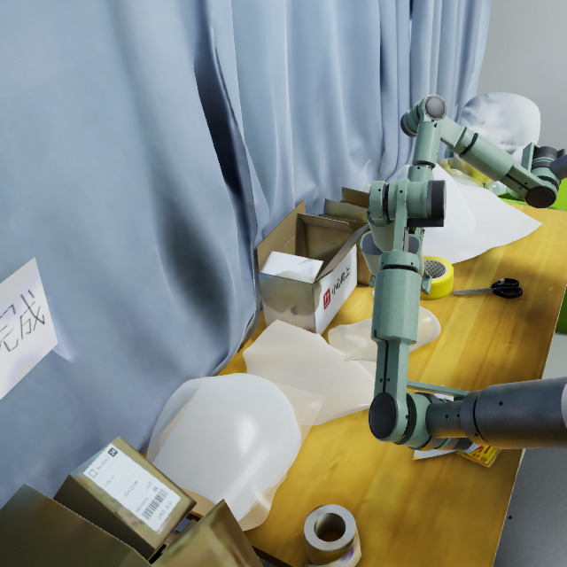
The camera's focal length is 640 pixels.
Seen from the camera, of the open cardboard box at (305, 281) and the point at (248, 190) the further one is the open cardboard box at (305, 281).
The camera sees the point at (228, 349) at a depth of 4 ft.
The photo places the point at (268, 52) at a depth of 4 ft.
